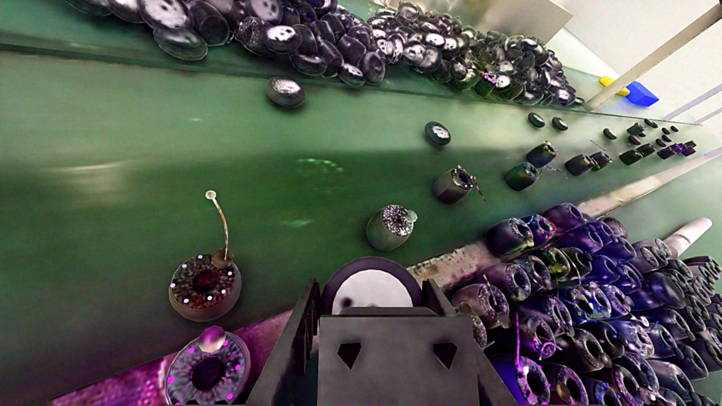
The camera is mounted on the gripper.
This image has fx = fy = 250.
Prompt: The surface at 404,100 — depth, in millimetres? Answer in JSON.
Response: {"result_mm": 552}

Prompt: So how far away from us is the surface at 632,162 in this picture, in millimetres? Answer in JSON.
Response: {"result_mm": 959}

Prompt: Estimate the camera's range to the surface at 489,104. (in millimetres) Answer in JSON.
Response: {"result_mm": 739}

Prompt: i need the depth for the surface at 187,154
(in millimetres) Answer in JSON.
Response: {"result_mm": 290}

Prompt: For the surface at 346,80 and the surface at 447,109, which is farther from the camera? Answer in JSON.
Response: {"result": "surface at 447,109"}

